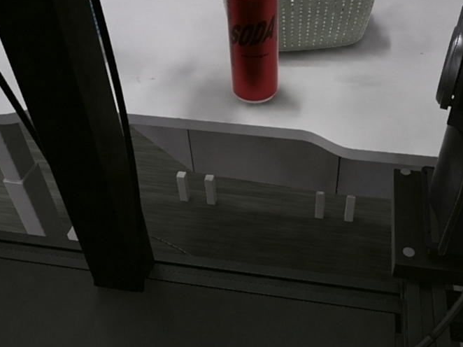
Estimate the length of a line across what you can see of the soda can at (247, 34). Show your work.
Actual size ≈ 5.6 cm
Edges: (228, 34), (278, 34)
Size in the image = 278 - 228 = 50 px
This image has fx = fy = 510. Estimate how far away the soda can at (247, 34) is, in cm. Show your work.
Depth = focal length × actual size / size in the image = 510 × 5.6 / 50 = 57.1 cm
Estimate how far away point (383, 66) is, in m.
0.68
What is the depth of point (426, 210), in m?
0.42
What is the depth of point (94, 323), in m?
0.41
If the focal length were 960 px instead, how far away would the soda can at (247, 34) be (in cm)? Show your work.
Depth = focal length × actual size / size in the image = 960 × 5.6 / 50 = 107.5 cm
